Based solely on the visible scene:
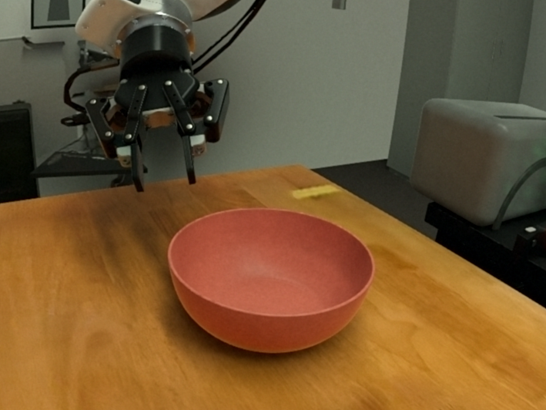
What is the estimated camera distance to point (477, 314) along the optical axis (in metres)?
0.386

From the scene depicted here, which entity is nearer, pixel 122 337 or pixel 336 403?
pixel 336 403

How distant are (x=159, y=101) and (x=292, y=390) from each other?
270 mm

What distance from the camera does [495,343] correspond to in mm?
346

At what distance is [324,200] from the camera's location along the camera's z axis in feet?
2.029

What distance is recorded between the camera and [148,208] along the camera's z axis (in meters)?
0.548

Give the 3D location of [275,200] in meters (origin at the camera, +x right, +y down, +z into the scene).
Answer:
(0.003, -0.006, 0.605)

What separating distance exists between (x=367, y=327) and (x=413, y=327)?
0.043m

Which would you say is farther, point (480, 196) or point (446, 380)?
point (480, 196)

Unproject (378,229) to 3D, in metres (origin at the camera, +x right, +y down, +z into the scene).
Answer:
(0.135, 0.031, 0.547)

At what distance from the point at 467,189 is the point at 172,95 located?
0.400 m

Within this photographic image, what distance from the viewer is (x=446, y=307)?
1.303ft

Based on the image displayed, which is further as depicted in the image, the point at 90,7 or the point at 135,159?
the point at 90,7

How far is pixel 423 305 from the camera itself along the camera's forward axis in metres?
0.399

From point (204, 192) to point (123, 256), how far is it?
0.198 meters

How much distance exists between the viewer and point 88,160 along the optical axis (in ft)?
5.761

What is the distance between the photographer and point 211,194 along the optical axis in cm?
60.6
